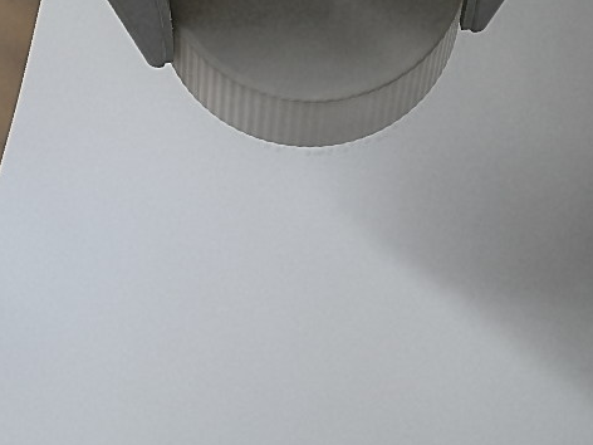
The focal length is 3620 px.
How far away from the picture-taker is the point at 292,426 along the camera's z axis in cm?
49.4

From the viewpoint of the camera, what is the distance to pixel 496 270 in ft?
1.64

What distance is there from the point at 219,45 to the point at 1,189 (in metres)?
0.09

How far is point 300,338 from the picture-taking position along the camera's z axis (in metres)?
0.50

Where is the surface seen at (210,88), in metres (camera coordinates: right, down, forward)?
(-0.010, -0.016, 0.429)

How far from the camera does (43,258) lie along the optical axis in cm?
50.1

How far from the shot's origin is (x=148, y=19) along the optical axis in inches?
16.39

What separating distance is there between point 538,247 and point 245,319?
42 millimetres

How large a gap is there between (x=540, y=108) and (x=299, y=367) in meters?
0.05

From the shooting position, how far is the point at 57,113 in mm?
506

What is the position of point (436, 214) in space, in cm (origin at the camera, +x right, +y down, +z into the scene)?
(1.9, -0.1, 50.1)

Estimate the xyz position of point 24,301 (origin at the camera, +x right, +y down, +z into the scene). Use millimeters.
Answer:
(-38, 11, 500)

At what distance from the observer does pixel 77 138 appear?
50.5cm

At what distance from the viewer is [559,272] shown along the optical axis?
0.50m

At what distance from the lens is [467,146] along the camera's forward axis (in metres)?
0.50
